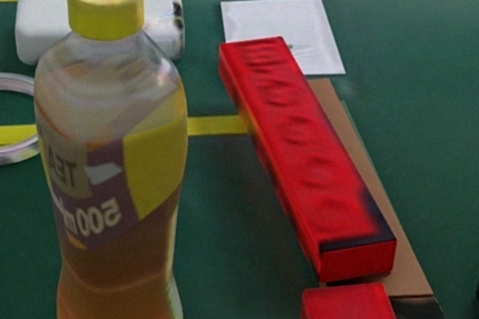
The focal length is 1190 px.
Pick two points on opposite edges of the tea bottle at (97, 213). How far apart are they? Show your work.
Physical size ≈ 5.8 cm
Opposite edges: (54, 217), (177, 208)
Apparent size = √((177 − 54)² + (217 − 208)²) = 123 px
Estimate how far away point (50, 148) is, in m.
0.519
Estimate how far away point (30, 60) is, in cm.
82.8
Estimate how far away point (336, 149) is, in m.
0.697
